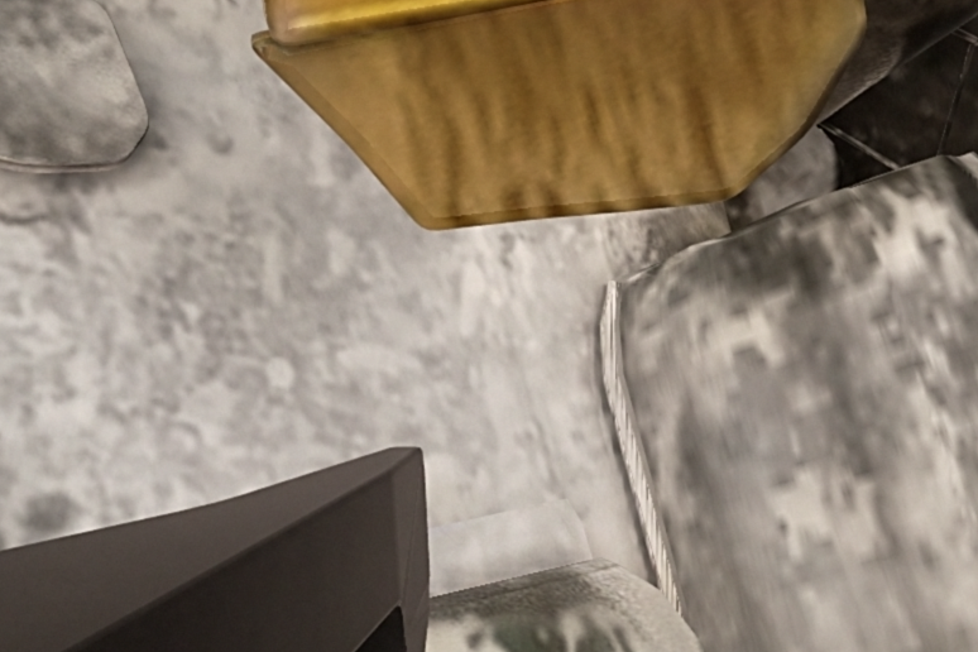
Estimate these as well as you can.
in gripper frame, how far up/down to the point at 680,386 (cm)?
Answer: down: 11.8
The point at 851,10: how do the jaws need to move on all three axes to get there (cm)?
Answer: right: 3.1, up: 2.2 and forward: 13.0
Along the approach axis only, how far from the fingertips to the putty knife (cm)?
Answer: 25.0
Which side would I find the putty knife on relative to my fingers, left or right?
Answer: left
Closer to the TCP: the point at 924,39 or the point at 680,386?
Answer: point at 680,386
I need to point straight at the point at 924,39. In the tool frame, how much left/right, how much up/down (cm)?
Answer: right: 10.9 and down: 2.4
